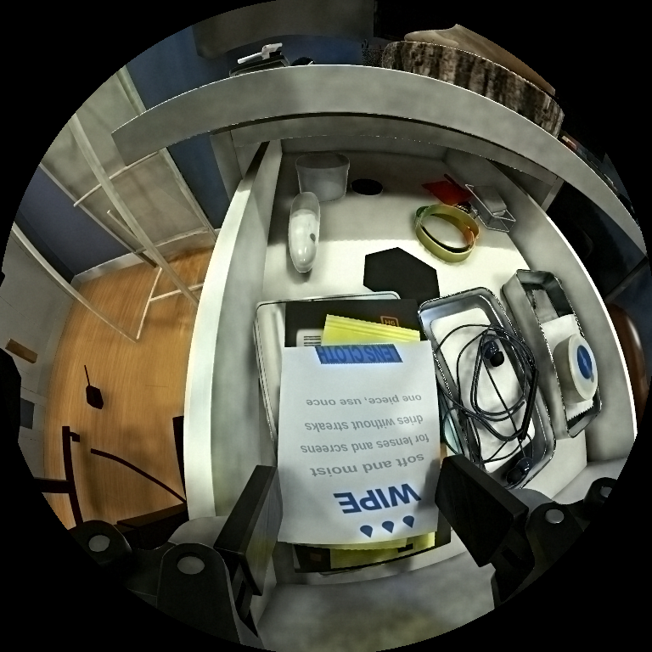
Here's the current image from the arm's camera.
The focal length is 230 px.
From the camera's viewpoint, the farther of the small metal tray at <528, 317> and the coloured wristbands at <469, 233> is the coloured wristbands.
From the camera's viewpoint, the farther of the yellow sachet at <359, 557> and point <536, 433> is point <536, 433>.
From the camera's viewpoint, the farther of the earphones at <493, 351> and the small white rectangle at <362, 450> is the earphones.
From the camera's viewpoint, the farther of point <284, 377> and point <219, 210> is point <219, 210>.
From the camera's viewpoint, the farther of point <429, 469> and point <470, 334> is point <470, 334>.
